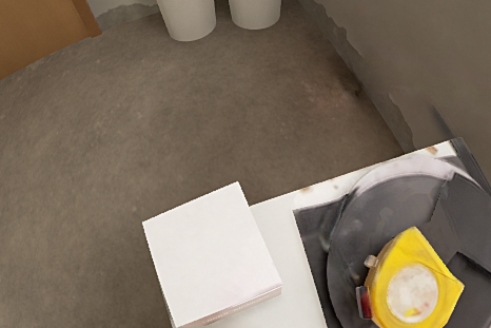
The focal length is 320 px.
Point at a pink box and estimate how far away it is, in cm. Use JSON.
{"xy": [220, 237], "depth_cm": 23.4}
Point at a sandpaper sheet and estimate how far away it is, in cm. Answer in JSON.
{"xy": [477, 236], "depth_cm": 30.7}
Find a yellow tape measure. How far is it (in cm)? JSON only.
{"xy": [393, 297], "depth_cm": 25.5}
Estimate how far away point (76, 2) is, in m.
1.255
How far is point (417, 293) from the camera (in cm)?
25.4
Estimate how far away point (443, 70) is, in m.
0.849
